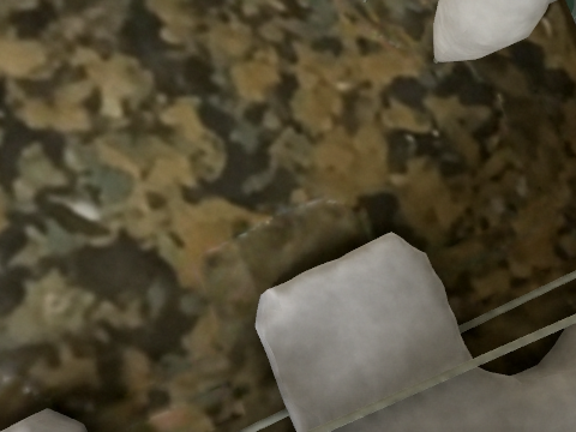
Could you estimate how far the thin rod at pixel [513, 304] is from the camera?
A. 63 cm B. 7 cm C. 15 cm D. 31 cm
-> C. 15 cm
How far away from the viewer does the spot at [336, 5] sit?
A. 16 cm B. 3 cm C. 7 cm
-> A. 16 cm
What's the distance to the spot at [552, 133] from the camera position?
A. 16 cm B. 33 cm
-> A. 16 cm
